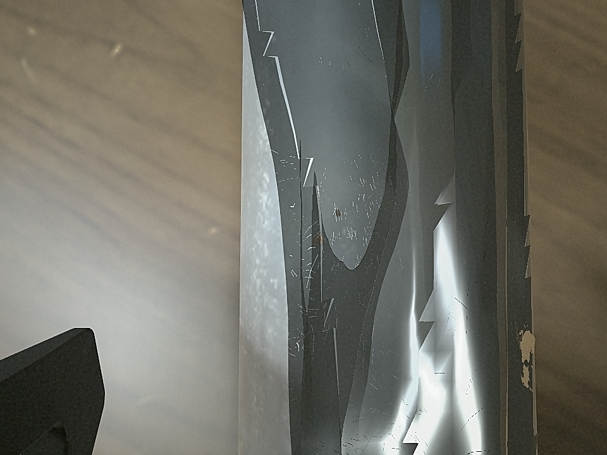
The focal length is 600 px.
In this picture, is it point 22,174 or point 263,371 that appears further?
point 22,174

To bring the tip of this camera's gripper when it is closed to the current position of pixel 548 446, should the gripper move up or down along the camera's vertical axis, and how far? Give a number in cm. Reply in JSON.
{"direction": "down", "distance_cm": 3.2}

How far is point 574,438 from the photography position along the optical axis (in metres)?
0.15

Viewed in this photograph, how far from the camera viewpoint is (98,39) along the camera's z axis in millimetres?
155

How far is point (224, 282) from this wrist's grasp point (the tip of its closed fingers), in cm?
6.5

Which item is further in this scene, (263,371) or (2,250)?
(2,250)

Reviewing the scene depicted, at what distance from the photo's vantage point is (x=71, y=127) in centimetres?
15.3

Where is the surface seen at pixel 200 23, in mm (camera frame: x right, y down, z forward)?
(-27, -53, 156)

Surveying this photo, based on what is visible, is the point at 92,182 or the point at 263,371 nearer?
the point at 263,371

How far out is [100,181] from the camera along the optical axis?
0.499 feet

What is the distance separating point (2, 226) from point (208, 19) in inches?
2.91

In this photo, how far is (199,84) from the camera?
15.4cm

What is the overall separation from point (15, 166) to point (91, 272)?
0.03 meters

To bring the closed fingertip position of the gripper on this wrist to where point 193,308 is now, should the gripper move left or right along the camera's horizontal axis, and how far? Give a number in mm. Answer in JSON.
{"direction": "left", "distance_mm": 40}

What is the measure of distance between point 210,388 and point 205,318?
0.056 feet

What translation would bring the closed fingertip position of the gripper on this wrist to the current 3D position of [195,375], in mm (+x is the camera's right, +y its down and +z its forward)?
(-39, 15, 54)

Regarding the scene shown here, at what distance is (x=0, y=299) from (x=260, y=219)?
3.08 inches

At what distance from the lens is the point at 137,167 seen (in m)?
0.15

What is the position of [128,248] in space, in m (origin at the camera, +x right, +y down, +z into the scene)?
(-0.044, 0.005, 0.151)

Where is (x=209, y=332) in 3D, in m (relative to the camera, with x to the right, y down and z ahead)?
(-0.023, 0.026, 0.149)

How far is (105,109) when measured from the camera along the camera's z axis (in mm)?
154

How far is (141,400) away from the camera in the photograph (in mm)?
147

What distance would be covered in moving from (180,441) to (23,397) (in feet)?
0.27

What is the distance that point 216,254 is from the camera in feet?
0.49

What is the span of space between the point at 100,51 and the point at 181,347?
78 mm
